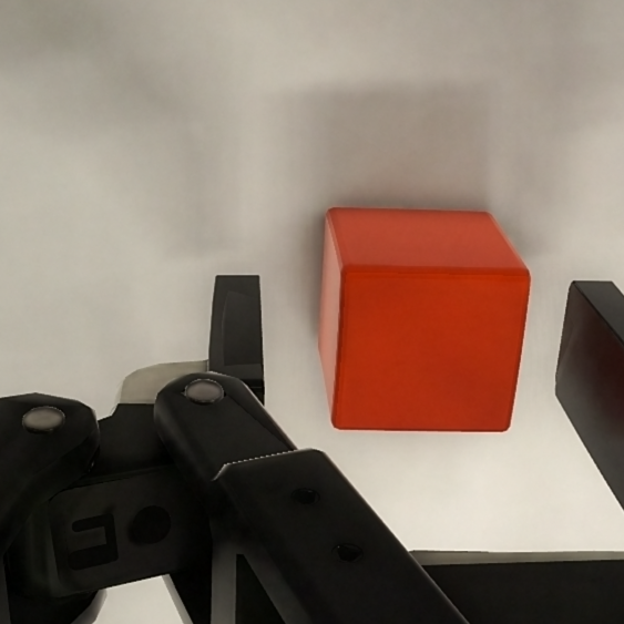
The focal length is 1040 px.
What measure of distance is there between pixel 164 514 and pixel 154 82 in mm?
81

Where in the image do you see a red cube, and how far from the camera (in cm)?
(387, 334), 16.2 cm

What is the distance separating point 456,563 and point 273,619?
0.063 feet

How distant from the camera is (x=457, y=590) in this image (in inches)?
3.84

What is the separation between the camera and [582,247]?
0.191 meters

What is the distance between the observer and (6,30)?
0.168 metres

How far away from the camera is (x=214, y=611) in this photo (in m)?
0.110

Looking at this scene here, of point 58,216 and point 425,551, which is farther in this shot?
point 58,216

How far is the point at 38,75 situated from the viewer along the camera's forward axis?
0.171 meters

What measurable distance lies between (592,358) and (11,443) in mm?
89

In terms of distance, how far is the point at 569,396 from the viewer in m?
0.169

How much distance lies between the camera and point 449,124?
0.588 ft

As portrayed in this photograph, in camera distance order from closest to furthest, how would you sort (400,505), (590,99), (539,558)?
(539,558) < (590,99) < (400,505)

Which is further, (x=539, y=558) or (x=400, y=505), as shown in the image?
(x=400, y=505)

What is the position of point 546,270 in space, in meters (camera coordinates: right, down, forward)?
(0.043, -0.008, 0.192)

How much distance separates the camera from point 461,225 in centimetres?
17.8

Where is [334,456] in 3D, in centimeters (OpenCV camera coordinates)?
(0.4, 2.8, 20.6)
